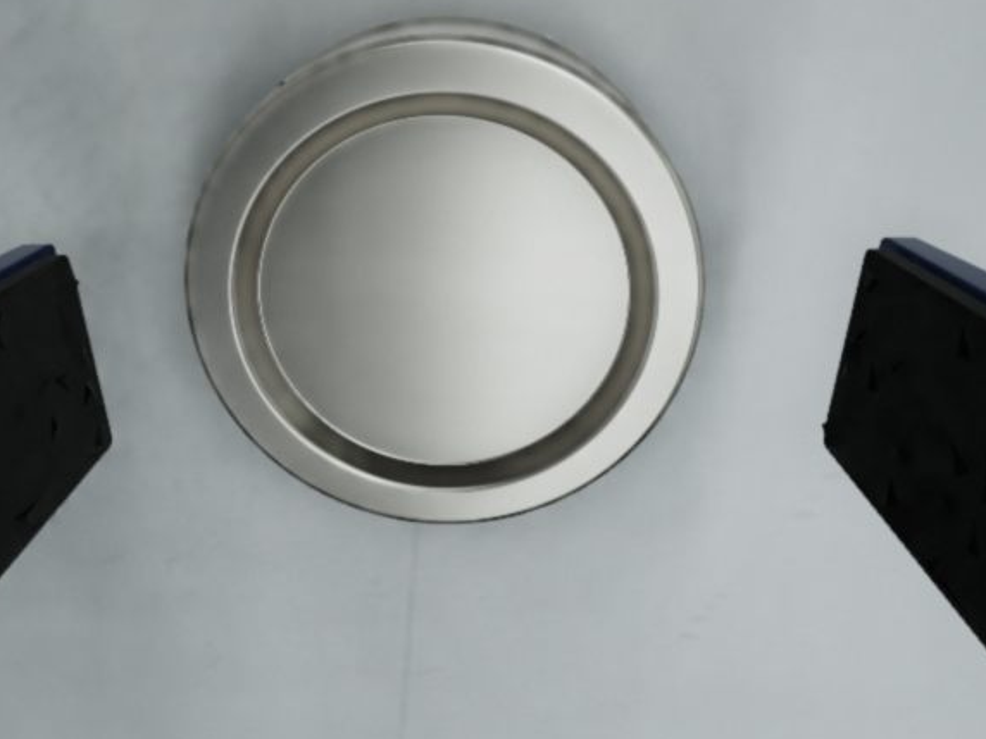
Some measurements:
viewer distance to the silver metal lid: 11 cm.
the silver metal lid - width: 7 cm.
